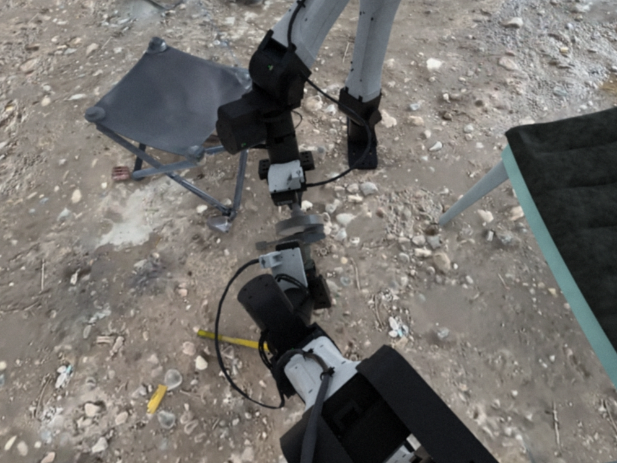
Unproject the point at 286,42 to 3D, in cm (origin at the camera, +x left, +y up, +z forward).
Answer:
(3.1, 26.6, 46.1)

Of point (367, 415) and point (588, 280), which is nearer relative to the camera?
point (367, 415)

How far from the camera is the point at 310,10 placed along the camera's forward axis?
0.449 m

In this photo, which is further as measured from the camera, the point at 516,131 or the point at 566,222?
the point at 516,131

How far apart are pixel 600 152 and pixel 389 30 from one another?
1.268ft

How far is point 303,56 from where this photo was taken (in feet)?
1.542

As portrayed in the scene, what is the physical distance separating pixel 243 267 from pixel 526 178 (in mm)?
429

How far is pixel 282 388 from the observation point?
0.394 metres

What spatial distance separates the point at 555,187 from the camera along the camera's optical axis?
37.7cm

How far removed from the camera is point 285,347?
435 millimetres

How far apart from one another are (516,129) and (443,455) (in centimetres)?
40.9

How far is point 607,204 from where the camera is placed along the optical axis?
0.366 metres

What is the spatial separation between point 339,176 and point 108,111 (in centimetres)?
49.7

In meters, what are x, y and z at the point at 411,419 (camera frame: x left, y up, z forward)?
(-0.059, -0.108, 0.183)

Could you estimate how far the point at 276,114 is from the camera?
20.77 inches

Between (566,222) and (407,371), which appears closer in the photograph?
(407,371)

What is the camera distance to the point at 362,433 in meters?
0.202
